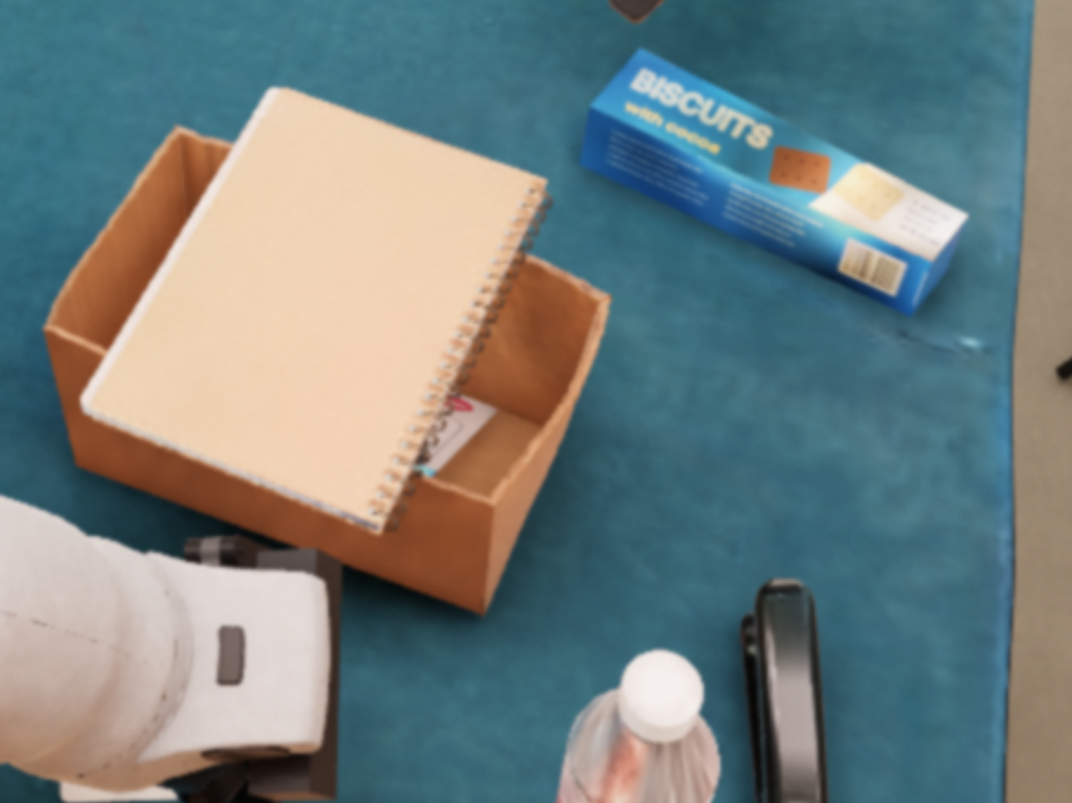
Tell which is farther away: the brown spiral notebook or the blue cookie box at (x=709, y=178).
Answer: blue cookie box
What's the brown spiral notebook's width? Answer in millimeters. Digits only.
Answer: 158
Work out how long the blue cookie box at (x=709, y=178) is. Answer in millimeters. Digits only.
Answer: 216
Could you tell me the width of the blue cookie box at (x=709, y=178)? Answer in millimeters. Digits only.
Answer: 72
